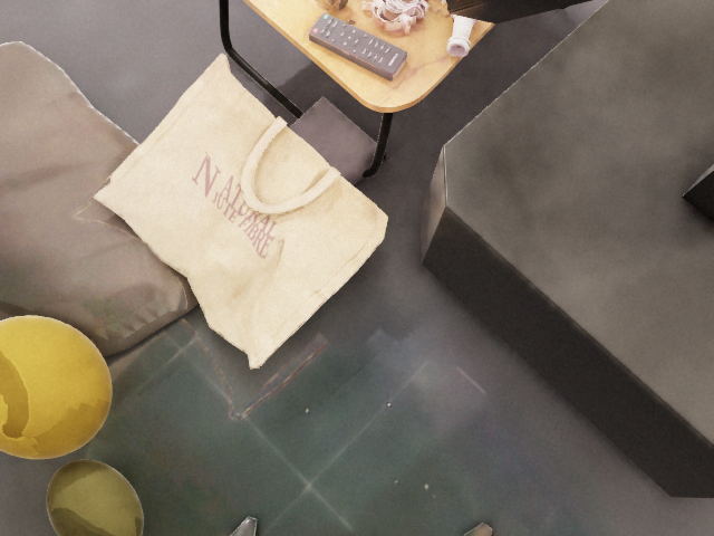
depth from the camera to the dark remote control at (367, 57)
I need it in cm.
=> Roughly 80.5 cm from the viewpoint.
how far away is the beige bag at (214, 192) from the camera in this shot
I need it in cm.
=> I'd estimate 87.0 cm.
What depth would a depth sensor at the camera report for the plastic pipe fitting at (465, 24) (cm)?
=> 81.5 cm or so.
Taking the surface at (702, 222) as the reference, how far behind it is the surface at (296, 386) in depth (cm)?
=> It's 14.6 cm farther away.
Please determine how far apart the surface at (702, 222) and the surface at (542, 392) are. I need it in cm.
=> About 33.1 cm apart.
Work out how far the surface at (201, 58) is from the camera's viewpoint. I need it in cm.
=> Depth: 110.1 cm.
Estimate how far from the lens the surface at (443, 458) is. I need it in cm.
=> About 87.3 cm.
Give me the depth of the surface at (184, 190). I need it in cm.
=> About 85.3 cm from the camera.
